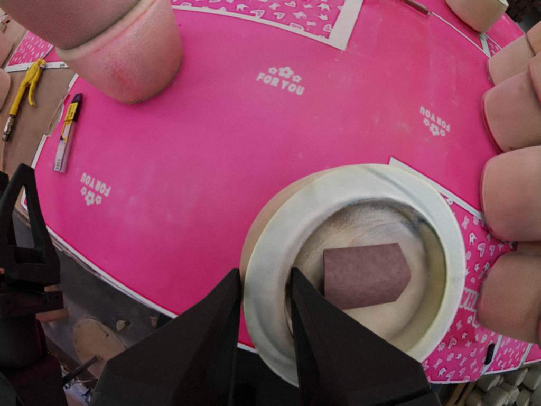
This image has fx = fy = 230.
Please tell me whether the yellow air blow gun near 36,79 or the pale cylinder near 112,57 is farther from the camera.
The yellow air blow gun, by depth.
What's the distance from my viewpoint to pixel 367,108? [millimetres]
It's 268 mm away.
From where this photo was taken, how far away is pixel 132,310? [millimetres]
856 mm, roughly.
Estimate the distance from the camera to pixel 19,204. [millimetres]
241 mm.
What's the depth of pixel 465,122 in this frame? [millimetres]
Somewhere near 274 mm.
